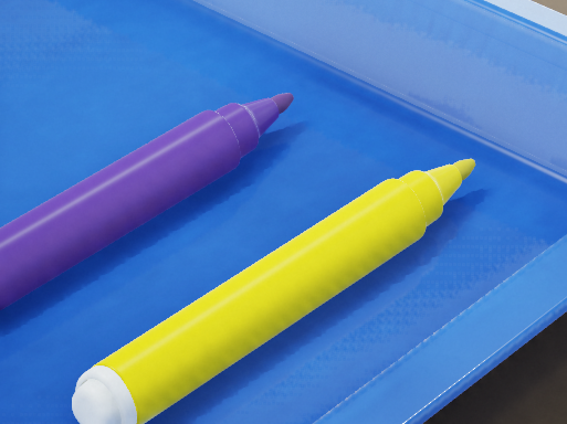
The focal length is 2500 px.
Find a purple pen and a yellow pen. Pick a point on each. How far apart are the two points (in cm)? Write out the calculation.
Purple pen: pixel (164, 170), depth ≈ 56.7 cm
Yellow pen: pixel (281, 297), depth ≈ 53.1 cm
Gap across the image ≈ 3.8 cm
Depth gap = 56.7 - 53.1 = 3.6 cm
Straight-line distance = √(gap across the image² + depth gap²) = √(3.8² + 3.6²) = 5.2 cm
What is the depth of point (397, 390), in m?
0.482
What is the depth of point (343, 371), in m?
0.530
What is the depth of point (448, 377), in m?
0.487
